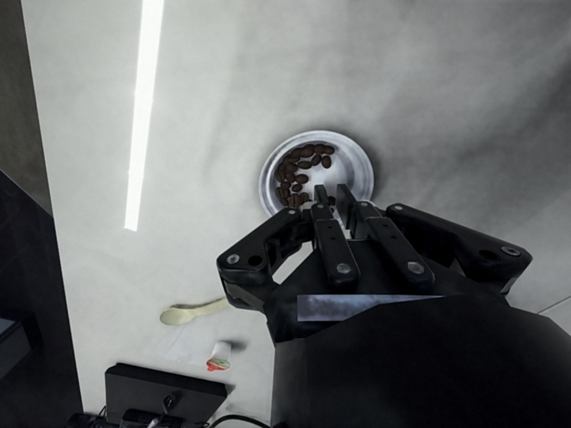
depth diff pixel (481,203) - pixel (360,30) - 0.060 metres
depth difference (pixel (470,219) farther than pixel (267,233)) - 0.096 metres
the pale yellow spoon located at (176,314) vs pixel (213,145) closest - pixel (213,145)
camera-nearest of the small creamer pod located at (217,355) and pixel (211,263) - pixel (211,263)
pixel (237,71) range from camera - 0.138 metres
